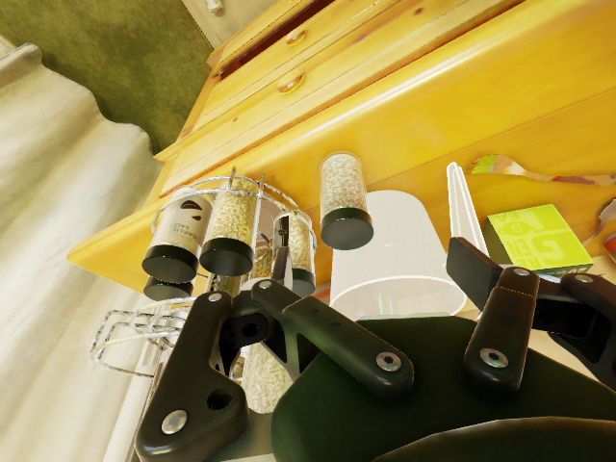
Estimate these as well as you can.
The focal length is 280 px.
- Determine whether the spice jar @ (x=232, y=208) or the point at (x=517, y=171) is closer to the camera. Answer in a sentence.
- That would be the spice jar @ (x=232, y=208).
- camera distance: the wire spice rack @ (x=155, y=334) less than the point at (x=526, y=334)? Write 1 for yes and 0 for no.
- 0
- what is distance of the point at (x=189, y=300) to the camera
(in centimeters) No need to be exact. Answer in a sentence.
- Its depth is about 20 cm.
